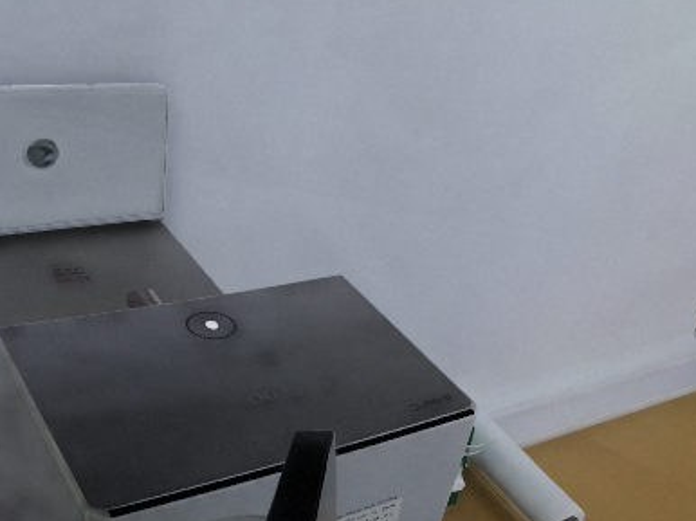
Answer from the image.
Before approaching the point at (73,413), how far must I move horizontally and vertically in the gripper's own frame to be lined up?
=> 15.8 cm left and 6.1 cm down.
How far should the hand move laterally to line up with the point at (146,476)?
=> 12.3 cm left.
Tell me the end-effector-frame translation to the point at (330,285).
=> 6.6 cm left, 4.5 cm down and 29.2 cm forward.
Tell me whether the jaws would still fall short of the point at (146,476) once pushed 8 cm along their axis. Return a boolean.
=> True
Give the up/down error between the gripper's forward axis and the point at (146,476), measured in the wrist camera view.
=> 7.4 cm down.
